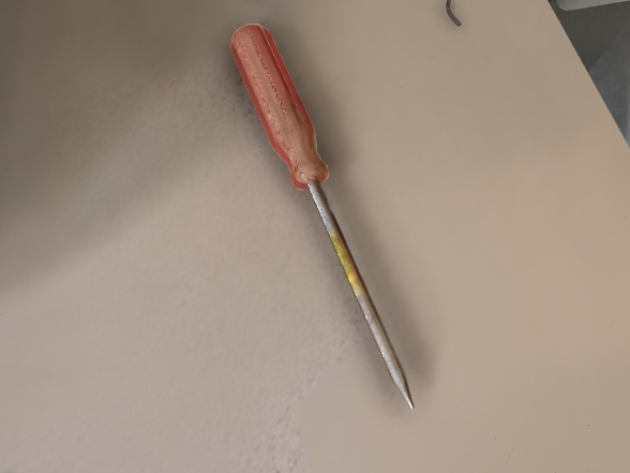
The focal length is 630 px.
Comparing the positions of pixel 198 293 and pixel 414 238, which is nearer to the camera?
pixel 198 293

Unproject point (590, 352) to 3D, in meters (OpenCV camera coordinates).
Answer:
(0.106, 0.044, 0.243)

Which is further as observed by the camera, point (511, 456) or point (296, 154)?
point (296, 154)

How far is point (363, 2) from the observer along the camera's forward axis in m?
0.303

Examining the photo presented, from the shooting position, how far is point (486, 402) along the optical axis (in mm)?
228

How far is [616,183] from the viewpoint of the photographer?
0.916 ft

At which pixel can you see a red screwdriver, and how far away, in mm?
(272, 100), 250 mm

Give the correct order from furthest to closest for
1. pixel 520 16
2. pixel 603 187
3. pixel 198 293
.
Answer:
pixel 520 16, pixel 603 187, pixel 198 293

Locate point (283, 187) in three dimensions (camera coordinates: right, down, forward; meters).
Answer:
(-0.013, -0.020, 0.253)

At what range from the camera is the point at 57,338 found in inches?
8.46

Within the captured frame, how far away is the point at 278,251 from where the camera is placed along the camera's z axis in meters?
0.241

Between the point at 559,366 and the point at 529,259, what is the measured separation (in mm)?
44

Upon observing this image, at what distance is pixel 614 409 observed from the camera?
0.768 ft

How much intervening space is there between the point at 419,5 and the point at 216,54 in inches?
4.08

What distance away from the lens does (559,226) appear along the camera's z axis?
0.265 metres

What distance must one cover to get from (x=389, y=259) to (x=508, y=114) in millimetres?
96

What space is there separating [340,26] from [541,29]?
10.2 centimetres

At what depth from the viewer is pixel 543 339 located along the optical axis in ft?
0.793
